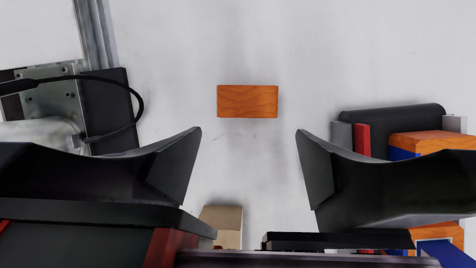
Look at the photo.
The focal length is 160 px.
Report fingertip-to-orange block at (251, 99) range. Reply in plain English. Straight-line range from the fingertips to the orange block at (251, 99): 3 cm.
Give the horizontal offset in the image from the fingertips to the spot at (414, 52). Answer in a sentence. To line the gripper up with the spot at (414, 52), it needs to move 21 cm right.
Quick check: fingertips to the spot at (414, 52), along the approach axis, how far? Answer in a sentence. Ignoring sideways offset, the spot at (414, 52) is ahead of the fingertips along the approach axis by 12 cm.
